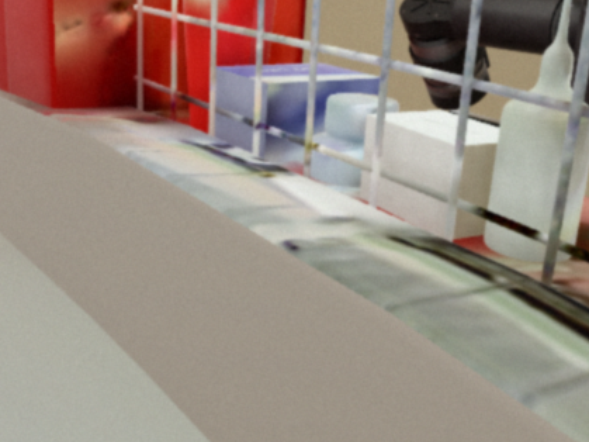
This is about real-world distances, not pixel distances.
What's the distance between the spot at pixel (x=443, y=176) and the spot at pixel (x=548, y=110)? 2.0 inches
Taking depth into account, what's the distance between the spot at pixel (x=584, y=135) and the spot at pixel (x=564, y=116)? 0.5 inches
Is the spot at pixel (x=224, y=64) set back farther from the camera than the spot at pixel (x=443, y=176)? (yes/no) yes
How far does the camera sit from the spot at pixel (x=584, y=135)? 12.1 inches
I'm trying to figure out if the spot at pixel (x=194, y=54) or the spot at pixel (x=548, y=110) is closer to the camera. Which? the spot at pixel (x=548, y=110)
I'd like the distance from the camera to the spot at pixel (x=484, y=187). 13.4 inches
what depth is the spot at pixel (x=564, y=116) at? 12.0 inches
